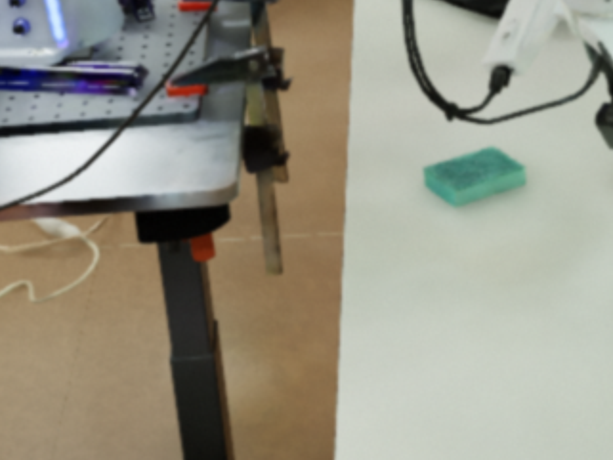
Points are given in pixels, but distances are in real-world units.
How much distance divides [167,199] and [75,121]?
17.3 cm

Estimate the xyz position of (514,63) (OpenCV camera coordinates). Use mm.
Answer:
(176, -140, 1791)

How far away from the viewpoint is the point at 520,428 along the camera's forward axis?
1703 mm

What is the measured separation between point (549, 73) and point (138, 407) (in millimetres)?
1130

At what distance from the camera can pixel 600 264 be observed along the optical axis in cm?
192.0

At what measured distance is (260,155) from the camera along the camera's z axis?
2150mm

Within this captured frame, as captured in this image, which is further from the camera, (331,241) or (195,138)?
(331,241)

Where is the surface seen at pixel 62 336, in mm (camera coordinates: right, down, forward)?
(-389, 170, 3397)

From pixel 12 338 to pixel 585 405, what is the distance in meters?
1.819

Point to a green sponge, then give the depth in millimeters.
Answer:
[449,186], 2036 millimeters

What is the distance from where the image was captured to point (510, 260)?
1940mm

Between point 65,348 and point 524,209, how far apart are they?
147.8 centimetres

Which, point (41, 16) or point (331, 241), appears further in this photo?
point (331, 241)

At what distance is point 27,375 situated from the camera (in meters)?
3.304

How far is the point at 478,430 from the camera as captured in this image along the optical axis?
5.597 feet

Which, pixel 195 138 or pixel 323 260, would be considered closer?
pixel 195 138

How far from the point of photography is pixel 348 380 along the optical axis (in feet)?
5.862

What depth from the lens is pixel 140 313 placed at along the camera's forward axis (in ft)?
11.291
